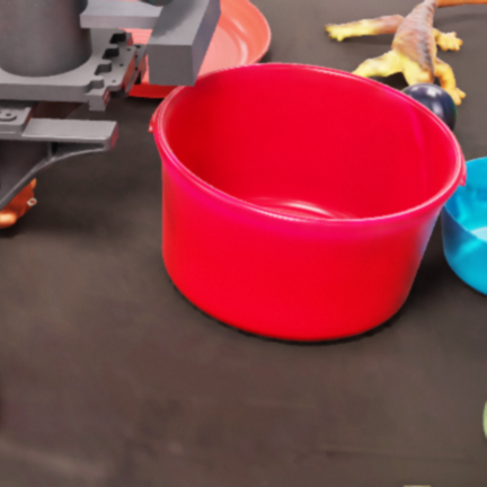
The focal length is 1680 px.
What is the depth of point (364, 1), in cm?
134.4
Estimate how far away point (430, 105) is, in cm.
112.7
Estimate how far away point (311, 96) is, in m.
1.049
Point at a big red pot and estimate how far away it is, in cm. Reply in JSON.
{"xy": [289, 175], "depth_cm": 107.6}
